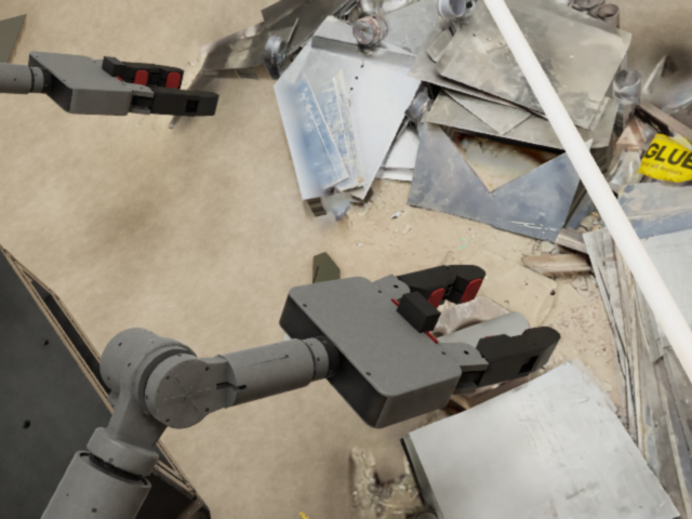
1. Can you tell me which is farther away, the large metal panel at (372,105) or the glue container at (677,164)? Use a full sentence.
Between the large metal panel at (372,105) and the glue container at (677,164), the greater distance from the camera belongs to the large metal panel.
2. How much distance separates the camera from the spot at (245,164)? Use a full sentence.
The range from the camera to the spot at (245,164) is 1.79 m.
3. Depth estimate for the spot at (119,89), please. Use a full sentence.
The photo places the spot at (119,89) at a depth of 1.35 m.
